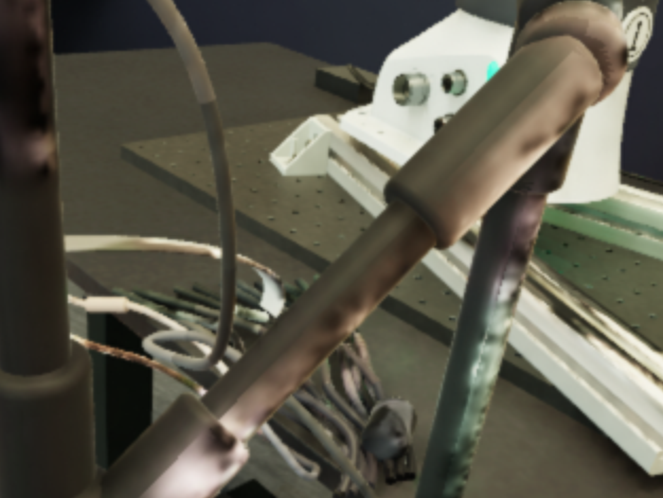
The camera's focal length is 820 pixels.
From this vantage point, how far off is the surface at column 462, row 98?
57.4cm.
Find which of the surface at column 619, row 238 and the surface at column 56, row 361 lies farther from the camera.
The surface at column 619, row 238.
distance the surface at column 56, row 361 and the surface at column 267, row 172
55.7cm.
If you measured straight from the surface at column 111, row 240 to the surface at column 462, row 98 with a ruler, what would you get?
26.3cm.
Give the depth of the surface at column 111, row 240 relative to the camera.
44.8cm.
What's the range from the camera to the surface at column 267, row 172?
71.9cm.
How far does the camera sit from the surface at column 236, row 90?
100.0cm.
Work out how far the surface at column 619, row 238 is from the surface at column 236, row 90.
51.5cm.
